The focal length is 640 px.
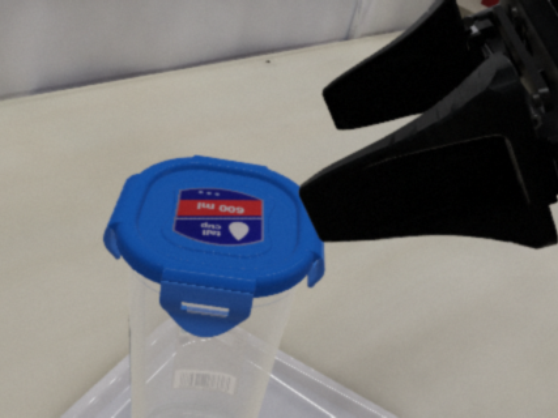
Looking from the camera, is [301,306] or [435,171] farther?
[301,306]

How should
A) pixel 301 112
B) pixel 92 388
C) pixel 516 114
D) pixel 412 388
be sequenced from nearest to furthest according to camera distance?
pixel 516 114 → pixel 92 388 → pixel 412 388 → pixel 301 112

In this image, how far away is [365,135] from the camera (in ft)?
2.315

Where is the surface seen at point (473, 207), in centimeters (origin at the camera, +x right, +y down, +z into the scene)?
(5.9, -0.1, 19.3)

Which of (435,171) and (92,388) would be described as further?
(92,388)

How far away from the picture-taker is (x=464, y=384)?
0.443 m

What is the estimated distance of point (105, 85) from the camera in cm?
69.9

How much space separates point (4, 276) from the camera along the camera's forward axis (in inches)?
17.89

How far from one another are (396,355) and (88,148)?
338 millimetres

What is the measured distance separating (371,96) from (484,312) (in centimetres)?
27.5

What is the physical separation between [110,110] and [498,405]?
18.01 inches

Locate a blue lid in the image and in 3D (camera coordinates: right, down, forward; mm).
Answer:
[221, 224], at (-23, 6, 260)

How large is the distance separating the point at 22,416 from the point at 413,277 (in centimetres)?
30.7

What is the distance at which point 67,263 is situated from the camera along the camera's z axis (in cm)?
47.5

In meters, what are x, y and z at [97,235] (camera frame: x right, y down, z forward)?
(-0.142, 0.021, 0.504)

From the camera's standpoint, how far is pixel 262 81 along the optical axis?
0.770 meters

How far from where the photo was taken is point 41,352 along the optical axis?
16.07 inches

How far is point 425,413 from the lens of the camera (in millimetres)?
418
